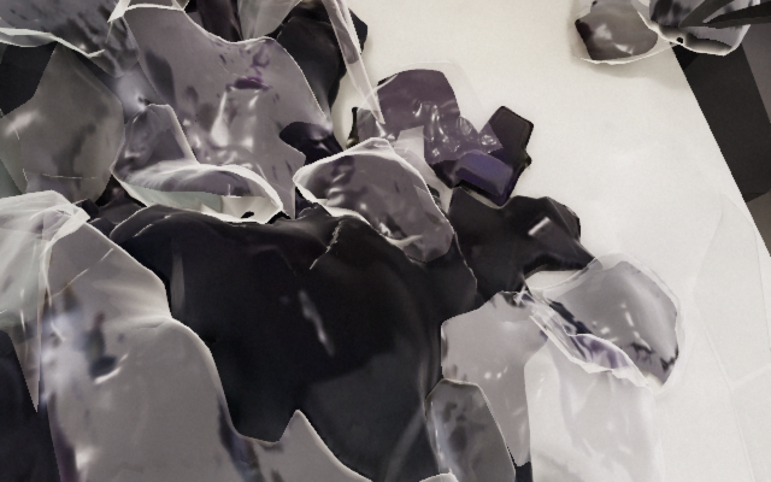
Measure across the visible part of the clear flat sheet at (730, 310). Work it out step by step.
True size ≈ 13.0 cm
Edges: (719, 222), (739, 379)
Size in the image = √((739 - 719)² + (379 - 222)²) = 158 px
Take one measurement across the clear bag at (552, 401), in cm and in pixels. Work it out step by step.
True size ≈ 10.3 cm
Edges: (504, 441), (618, 348)
Size in the image = √((618 - 504)² + (441 - 348)²) = 147 px
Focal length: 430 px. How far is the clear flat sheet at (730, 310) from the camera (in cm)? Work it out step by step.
Distance = focal length × true size / size in the image = 430 × 13.0 / 158 = 35.4 cm
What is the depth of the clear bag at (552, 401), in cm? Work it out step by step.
Distance = focal length × true size / size in the image = 430 × 10.3 / 147 = 30.1 cm
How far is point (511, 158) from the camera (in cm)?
39.1
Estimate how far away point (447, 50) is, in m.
0.443
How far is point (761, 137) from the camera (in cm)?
95.6
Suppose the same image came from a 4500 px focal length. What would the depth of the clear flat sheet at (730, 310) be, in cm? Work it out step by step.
Distance = focal length × true size / size in the image = 4500 × 13.0 / 158 = 370.3 cm
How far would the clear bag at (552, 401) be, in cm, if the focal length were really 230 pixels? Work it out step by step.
Distance = focal length × true size / size in the image = 230 × 10.3 / 147 = 16.1 cm
